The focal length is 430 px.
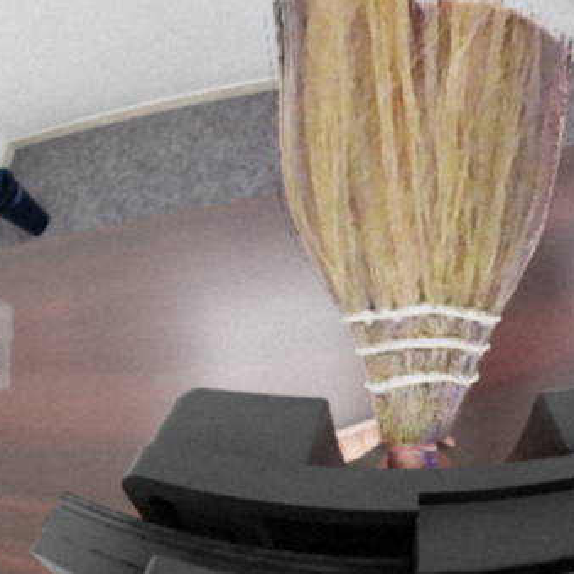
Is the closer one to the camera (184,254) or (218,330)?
(218,330)

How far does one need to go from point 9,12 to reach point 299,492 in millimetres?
1525

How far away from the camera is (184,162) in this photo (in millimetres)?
1374

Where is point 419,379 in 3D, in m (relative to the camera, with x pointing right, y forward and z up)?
(0.044, 0.140, -0.033)

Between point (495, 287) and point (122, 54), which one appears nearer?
point (495, 287)

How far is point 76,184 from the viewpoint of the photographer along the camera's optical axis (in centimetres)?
143.9

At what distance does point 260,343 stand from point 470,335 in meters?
0.281

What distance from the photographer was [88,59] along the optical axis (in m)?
1.197

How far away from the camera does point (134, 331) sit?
434 mm

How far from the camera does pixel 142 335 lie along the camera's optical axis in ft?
1.414

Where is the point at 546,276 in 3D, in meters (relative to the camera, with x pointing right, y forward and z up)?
(0.255, 0.370, 0.002)

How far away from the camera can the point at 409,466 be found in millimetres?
136

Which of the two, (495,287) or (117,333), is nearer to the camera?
(495,287)

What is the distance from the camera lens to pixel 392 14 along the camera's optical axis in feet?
0.520

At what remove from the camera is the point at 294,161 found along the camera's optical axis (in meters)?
0.161

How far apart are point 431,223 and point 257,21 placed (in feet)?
4.099

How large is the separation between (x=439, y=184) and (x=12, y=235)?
1715 mm

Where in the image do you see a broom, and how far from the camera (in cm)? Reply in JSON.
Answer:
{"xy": [431, 164], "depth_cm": 15.1}
